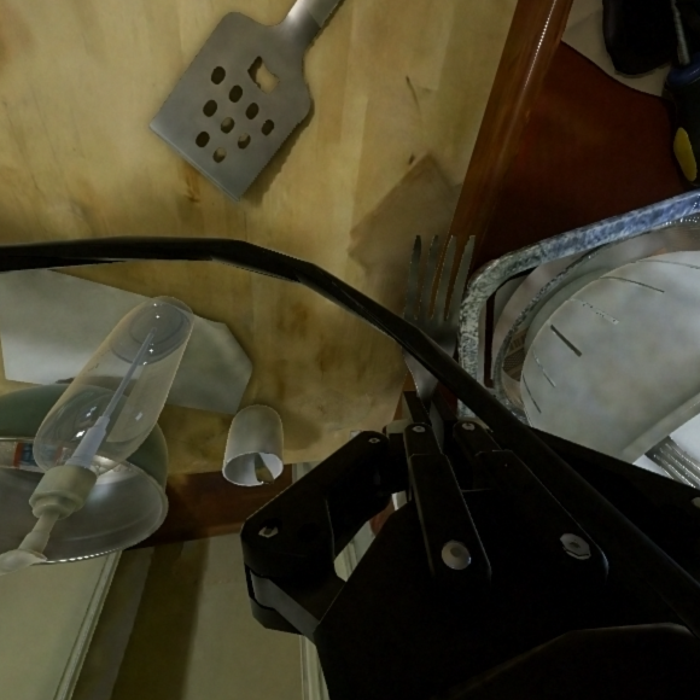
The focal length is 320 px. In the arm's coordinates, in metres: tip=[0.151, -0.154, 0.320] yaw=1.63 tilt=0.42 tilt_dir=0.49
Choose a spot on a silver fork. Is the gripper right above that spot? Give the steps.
Silver fork: pixel (659, 462)
Where the gripper would land: (339, 239)
Gap right in the picture ~ 0.253 m
Gap up in the picture ~ -0.144 m
Picture right, in the arm's axes = (cos(yaw), sin(yaw)) = (cos(1.63), sin(1.63)) = (-0.059, 0.998)
Picture up, in the arm's axes = (-sin(yaw), cos(yaw)) = (-0.998, -0.059)
Move = gap right * picture right + gap up * picture up = 0.253 * (-0.059, 0.998) + (-0.144) * (-0.998, -0.059) = (0.129, 0.261) m
Goal = tip + move = (0.151, -0.154) + (0.129, 0.261) = (0.280, 0.107) m
Distance to move = sqrt(0.129**2 + 0.261**2) = 0.291 m
Lined up (within 0.02 m)? 0.291 >= 0.02, so no
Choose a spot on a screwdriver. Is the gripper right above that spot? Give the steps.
Screwdriver: pixel (695, 115)
Where the gripper would land: (339, 239)
Gap right in the picture ~ 0.222 m
Gap up in the picture ~ 0.121 m
Picture right, in the arm's axes = (cos(yaw), sin(yaw)) = (cos(1.63), sin(1.63)) = (-0.059, 0.998)
Picture up, in the arm's axes = (-sin(yaw), cos(yaw)) = (-0.998, -0.059)
Move = gap right * picture right + gap up * picture up = 0.222 * (-0.059, 0.998) + 0.121 * (-0.998, -0.059) = (-0.134, 0.214) m
Goal = tip + move = (0.151, -0.154) + (-0.134, 0.214) = (0.017, 0.060) m
Distance to move = sqrt((-0.134)**2 + 0.214**2) = 0.252 m
Lined up (within 0.02 m)? 0.252 >= 0.02, so no
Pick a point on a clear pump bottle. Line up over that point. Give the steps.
Clear pump bottle: pixel (144, 380)
Where the gripper would land: (339, 239)
Gap right in the picture ~ -0.197 m
Gap up in the picture ~ -0.057 m
Picture right, in the arm's axes = (cos(yaw), sin(yaw)) = (cos(1.63), sin(1.63)) = (-0.059, 0.998)
Picture up, in the arm's axes = (-sin(yaw), cos(yaw)) = (-0.998, -0.059)
Move = gap right * picture right + gap up * picture up = -0.197 * (-0.059, 0.998) + (-0.057) * (-0.998, -0.059) = (0.069, -0.193) m
Goal = tip + move = (0.151, -0.154) + (0.069, -0.193) = (0.220, -0.347) m
Distance to move = sqrt(0.069**2 + (-0.193)**2) = 0.205 m
Lined up to begin with (within 0.02 m)? 0.205 >= 0.02, so no
